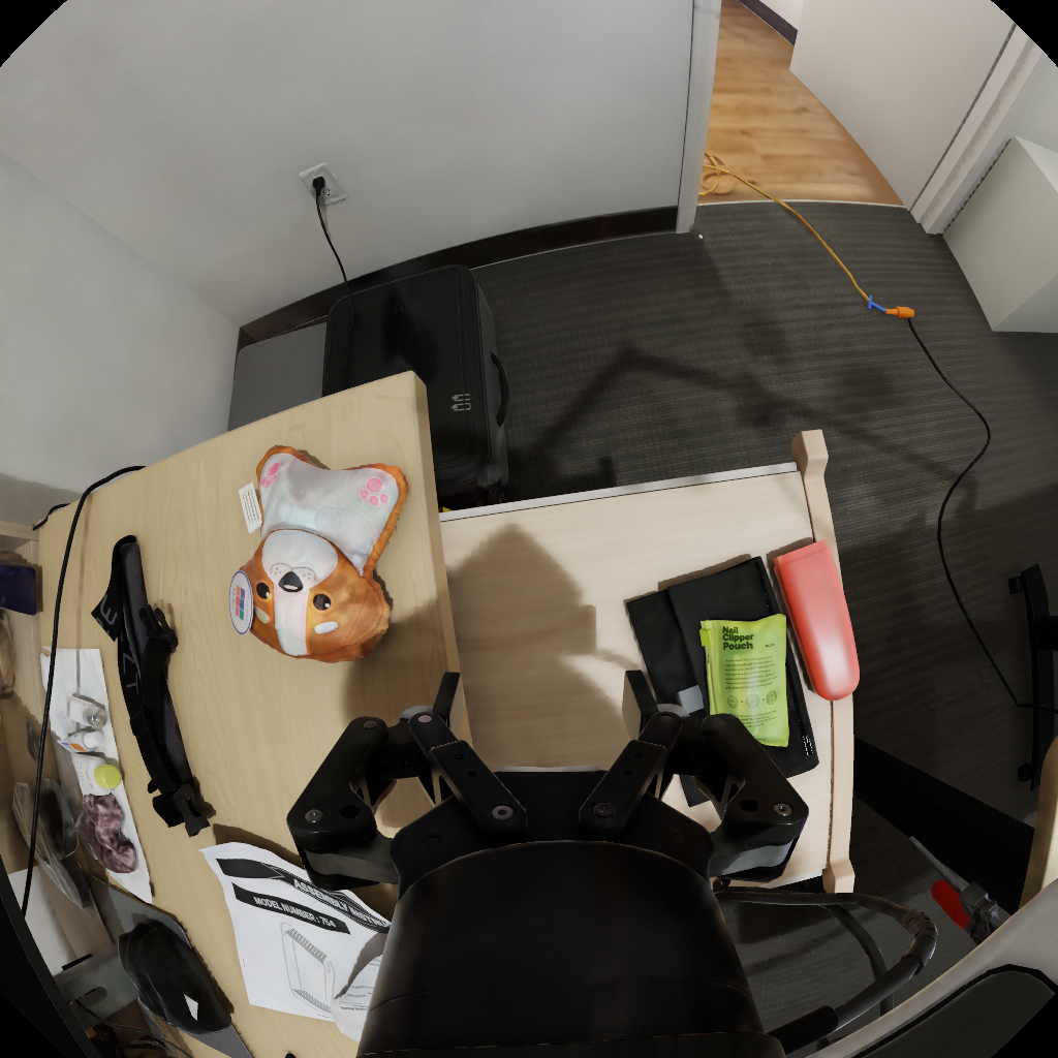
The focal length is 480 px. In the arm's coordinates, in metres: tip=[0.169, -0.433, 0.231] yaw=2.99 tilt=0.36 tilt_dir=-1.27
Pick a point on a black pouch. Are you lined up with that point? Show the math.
Black pouch: pixel (682, 668)
Where the gripper would land: (568, 651)
Error right in the image ≈ 0.082 m
Error up in the image ≈ -0.014 m
Image right, in the arm's axes = (cos(yaw), sin(yaw)) = (cos(2.99), sin(2.99)) = (-0.989, 0.151)
Image up, in the arm's axes = (-sin(yaw), cos(yaw)) = (-0.151, -0.989)
Move = error right * image right + error up * image up = 0.082 * (-0.989, 0.151) + (-0.014) * (-0.151, -0.989) = (-0.079, 0.026) m
Goal = tip + move = (0.169, -0.433) + (-0.079, 0.026) = (0.090, -0.407) m
Length of the move = sqrt((-0.079)^2 + 0.026^2) = 0.083 m
Lined up (within 0.02 m)? 0.083 >= 0.02, so no
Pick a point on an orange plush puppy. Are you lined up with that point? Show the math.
Orange plush puppy: pixel (305, 596)
Where the gripper would land: (568, 651)
Error right in the image ≈ -0.130 m
Error up in the image ≈ 0.038 m
Image right, in the arm's axes = (cos(yaw), sin(yaw)) = (cos(2.99), sin(2.99)) = (-0.989, 0.151)
Image up, in the arm's axes = (-sin(yaw), cos(yaw)) = (-0.151, -0.989)
Move = error right * image right + error up * image up = -0.130 * (-0.989, 0.151) + 0.038 * (-0.151, -0.989) = (0.123, -0.057) m
Goal = tip + move = (0.169, -0.433) + (0.123, -0.057) = (0.292, -0.490) m
Length of the move = sqrt(0.123^2 + (-0.057)^2) = 0.136 m
Lined up (within 0.02 m)? 0.136 >= 0.02, so no
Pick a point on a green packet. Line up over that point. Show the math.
Green packet: pixel (759, 667)
Where the gripper would land: (568, 651)
Error right in the image ≈ 0.130 m
Error up in the image ≈ -0.011 m
Image right, in the arm's axes = (cos(yaw), sin(yaw)) = (cos(2.99), sin(2.99)) = (-0.989, 0.151)
Image up, in the arm's axes = (-sin(yaw), cos(yaw)) = (-0.151, -0.989)
Move = error right * image right + error up * image up = 0.130 * (-0.989, 0.151) + (-0.011) * (-0.151, -0.989) = (-0.127, 0.031) m
Goal = tip + move = (0.169, -0.433) + (-0.127, 0.031) = (0.042, -0.402) m
Length of the move = sqrt((-0.127)^2 + 0.031^2) = 0.131 m
Lined up to begin with (within 0.02 m)? 0.131 >= 0.02, so no
